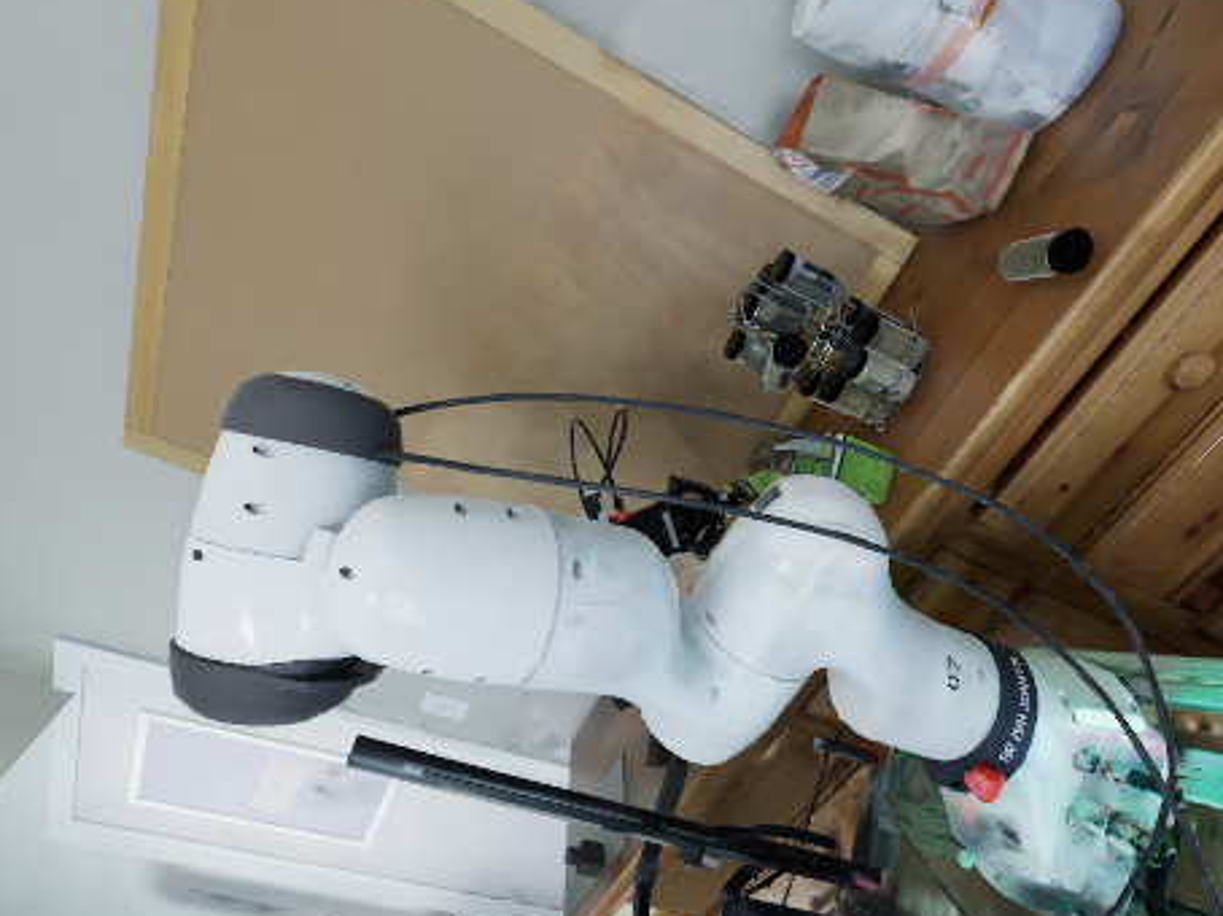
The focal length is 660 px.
The paper bag at (874,162): how wide? Answer: 149 millimeters
Along its longest axis, how long is the paper bag at (874,162)? Answer: 310 millimeters
I want to know how far the paper bag at (874,162) is from the camera. Answer: 846 millimeters
